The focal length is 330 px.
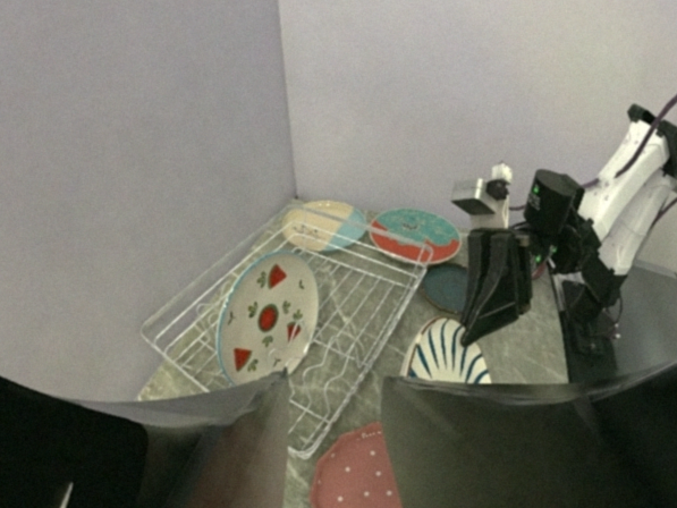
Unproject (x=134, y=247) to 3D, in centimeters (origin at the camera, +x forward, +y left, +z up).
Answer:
(40.3, 29.1, 0.8)

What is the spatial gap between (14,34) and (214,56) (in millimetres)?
357

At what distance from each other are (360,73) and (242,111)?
11.57 inches

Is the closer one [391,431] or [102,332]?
[391,431]

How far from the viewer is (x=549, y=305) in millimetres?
594

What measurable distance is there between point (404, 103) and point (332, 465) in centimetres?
72.9

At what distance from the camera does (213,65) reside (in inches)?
18.59

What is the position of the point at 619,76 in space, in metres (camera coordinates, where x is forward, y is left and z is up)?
(0.471, -0.658, 0.387)

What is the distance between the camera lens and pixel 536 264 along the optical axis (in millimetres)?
342

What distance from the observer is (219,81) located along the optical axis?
49.9 centimetres

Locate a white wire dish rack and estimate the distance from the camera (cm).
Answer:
(345, 220), 62.3 cm

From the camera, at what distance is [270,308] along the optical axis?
17.34 inches

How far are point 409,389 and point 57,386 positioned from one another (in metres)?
0.459

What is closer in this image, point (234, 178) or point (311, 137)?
point (234, 178)

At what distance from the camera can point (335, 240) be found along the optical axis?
0.749 metres

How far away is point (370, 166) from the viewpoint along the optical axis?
2.749 feet

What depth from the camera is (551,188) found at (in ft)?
1.022

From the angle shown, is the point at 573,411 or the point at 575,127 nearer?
the point at 573,411
